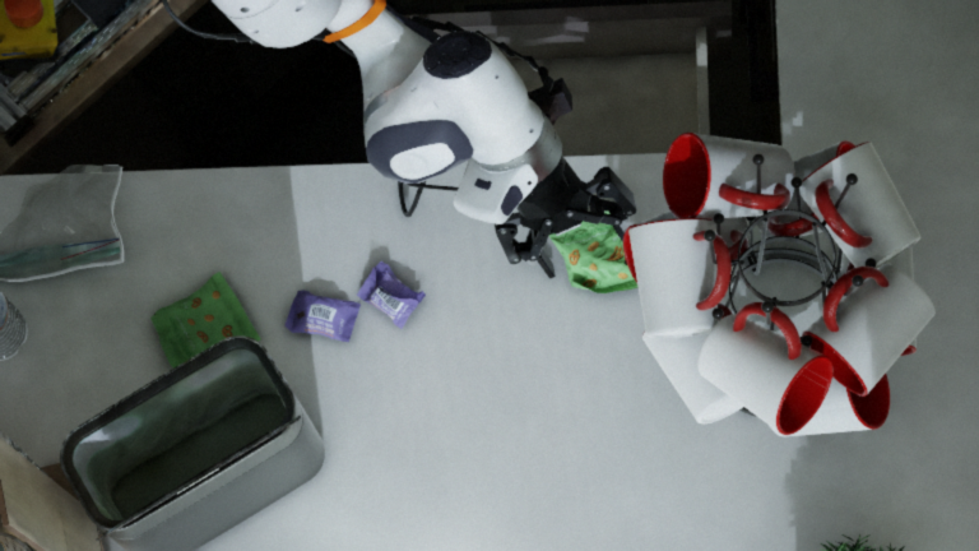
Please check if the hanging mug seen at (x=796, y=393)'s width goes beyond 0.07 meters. yes
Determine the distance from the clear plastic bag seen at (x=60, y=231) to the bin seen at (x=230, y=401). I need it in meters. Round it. 0.3 meters or so.
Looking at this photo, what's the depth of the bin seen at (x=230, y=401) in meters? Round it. 3.0 meters or so.
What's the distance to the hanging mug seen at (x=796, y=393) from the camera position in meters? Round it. Roughly 2.8 meters.
